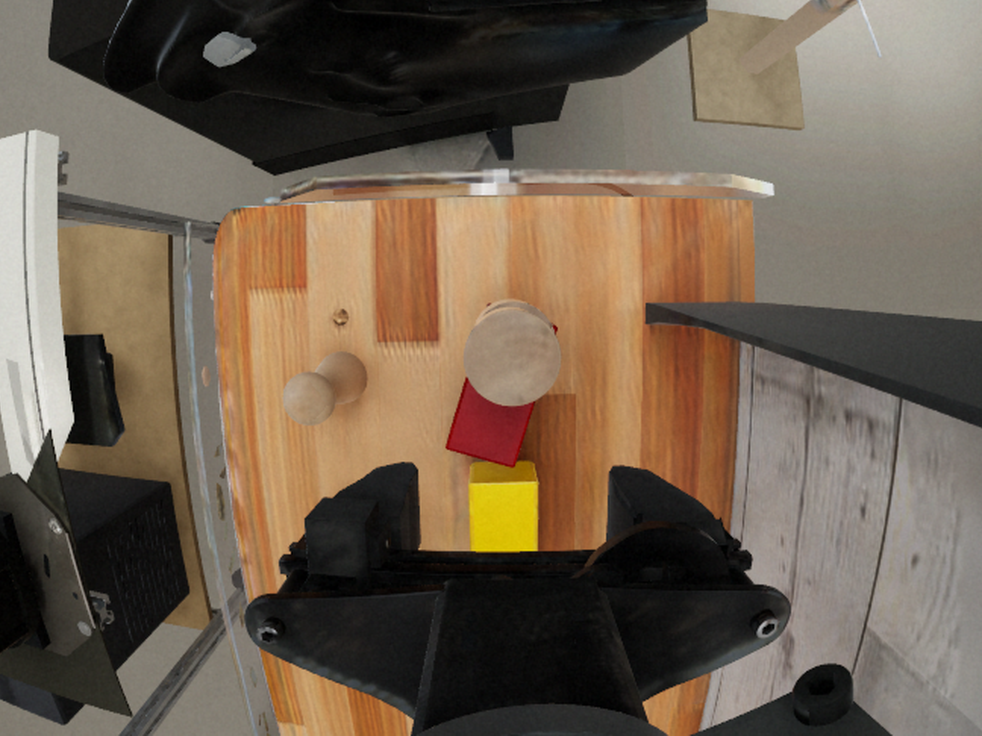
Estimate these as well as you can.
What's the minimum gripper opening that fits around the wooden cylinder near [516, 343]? I'd put it at 0.028 metres.
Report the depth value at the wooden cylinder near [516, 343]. The depth is 0.170 metres.
